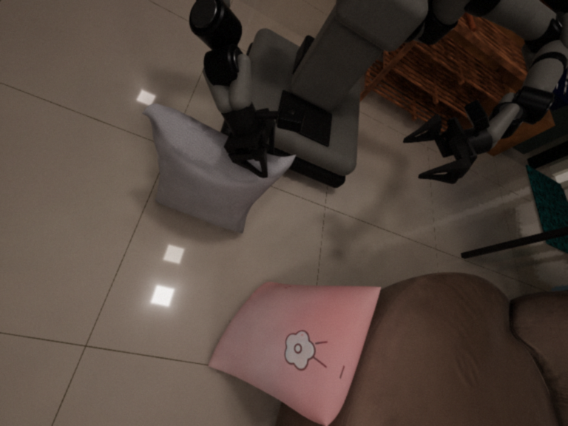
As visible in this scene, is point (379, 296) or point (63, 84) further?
point (63, 84)

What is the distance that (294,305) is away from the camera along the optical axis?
658mm

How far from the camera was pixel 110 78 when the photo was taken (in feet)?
3.112

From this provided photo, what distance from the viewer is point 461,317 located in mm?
640

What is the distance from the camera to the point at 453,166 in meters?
0.555

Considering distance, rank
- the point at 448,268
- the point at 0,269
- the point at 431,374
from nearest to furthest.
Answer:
1. the point at 431,374
2. the point at 0,269
3. the point at 448,268

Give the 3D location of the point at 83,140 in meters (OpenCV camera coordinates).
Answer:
(-0.584, -0.210, 0.844)

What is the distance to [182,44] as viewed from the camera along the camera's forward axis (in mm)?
1123

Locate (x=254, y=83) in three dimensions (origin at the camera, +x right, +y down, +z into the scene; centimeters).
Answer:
(-9.7, -42.1, 93.9)

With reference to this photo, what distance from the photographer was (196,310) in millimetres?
811

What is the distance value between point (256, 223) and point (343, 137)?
434 millimetres

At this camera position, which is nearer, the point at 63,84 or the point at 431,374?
the point at 431,374

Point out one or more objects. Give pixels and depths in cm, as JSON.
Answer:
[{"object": "grey pillow", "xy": [179, 135], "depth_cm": 54.0}, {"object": "pink pillow", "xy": [285, 354], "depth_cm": 56.6}]

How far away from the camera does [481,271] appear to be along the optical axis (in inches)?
55.66

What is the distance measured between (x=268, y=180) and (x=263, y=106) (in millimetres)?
431

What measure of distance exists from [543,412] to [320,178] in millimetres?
856

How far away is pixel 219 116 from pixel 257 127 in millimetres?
637

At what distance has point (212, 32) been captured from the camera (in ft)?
1.398
